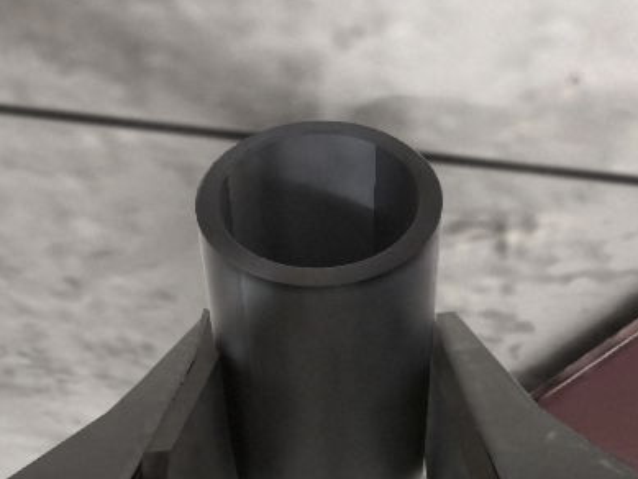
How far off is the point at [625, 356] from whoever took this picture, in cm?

16.2 centimetres

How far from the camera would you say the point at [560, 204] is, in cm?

15.1 centimetres

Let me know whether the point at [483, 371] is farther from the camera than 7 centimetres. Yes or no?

yes

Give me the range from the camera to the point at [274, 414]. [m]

0.117 metres

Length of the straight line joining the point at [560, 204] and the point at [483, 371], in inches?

1.8 inches

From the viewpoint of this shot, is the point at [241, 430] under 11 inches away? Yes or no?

yes

